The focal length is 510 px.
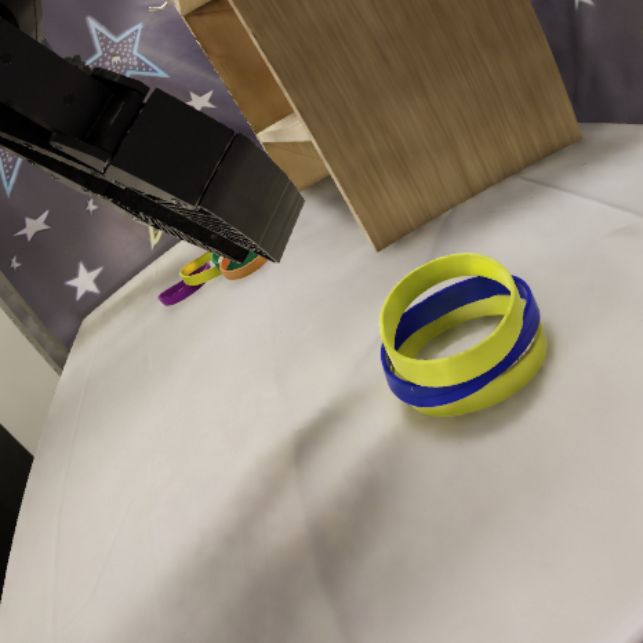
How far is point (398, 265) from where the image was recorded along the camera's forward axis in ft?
1.088

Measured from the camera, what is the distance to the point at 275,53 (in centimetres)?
30.3

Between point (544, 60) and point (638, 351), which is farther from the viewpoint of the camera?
point (544, 60)

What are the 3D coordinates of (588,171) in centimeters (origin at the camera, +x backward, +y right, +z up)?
(-30.9, 18.0, 11.0)

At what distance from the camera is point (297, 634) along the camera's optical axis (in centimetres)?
14.3

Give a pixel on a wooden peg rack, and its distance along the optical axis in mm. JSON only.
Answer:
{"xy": [446, 79], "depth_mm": 330}

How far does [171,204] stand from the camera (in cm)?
16.0

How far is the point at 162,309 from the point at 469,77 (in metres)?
0.430

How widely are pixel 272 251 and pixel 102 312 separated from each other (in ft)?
2.605

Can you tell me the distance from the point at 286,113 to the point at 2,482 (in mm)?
581

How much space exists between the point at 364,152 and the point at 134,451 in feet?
0.840

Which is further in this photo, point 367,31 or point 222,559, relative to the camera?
point 367,31

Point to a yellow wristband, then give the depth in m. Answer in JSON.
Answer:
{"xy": [493, 353], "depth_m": 0.168}

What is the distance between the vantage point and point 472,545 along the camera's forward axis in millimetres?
137

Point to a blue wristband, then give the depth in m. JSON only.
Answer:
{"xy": [530, 313], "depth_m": 0.183}

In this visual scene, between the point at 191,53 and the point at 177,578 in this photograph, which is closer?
the point at 177,578

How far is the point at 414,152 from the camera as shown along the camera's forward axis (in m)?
0.346

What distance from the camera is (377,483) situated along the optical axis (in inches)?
7.15

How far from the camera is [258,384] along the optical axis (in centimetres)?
29.9

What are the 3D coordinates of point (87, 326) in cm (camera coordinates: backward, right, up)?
(-86.3, -42.6, 0.3)
